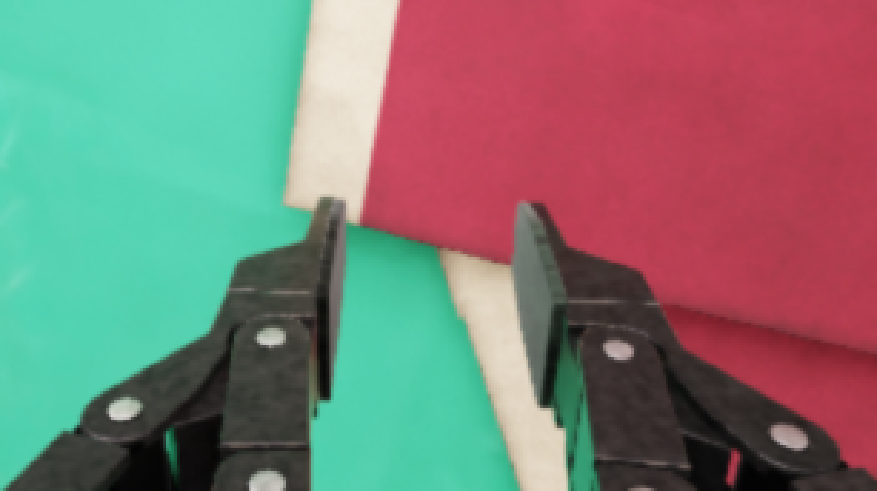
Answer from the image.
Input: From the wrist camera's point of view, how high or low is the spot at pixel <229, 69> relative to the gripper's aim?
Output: Up: 0.4 centimetres
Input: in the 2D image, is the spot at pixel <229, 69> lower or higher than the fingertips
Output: Higher
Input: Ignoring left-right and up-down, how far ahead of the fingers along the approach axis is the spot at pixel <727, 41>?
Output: Approximately 5.1 centimetres
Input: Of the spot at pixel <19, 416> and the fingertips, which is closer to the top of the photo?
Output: The fingertips
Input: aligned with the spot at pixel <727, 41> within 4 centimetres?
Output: No
